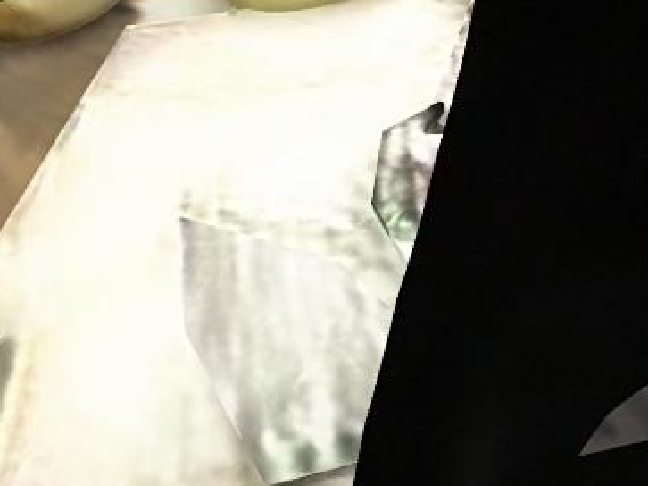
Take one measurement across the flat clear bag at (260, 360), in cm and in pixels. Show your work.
Real span ≈ 3.6 cm
Endpoints: (241, 441), (289, 246)
Span in the image = √((289 - 241)² + (441 - 246)²) = 201 px
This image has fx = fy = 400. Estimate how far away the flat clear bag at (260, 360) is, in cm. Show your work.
Distance = focal length · real span / span in the image = 400 · 3.6 / 201 = 7.2 cm
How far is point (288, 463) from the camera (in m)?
0.059
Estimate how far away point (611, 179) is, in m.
0.044
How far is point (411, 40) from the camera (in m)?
0.121
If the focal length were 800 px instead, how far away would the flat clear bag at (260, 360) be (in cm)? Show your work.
Distance = focal length · real span / span in the image = 800 · 3.6 / 201 = 14.3 cm
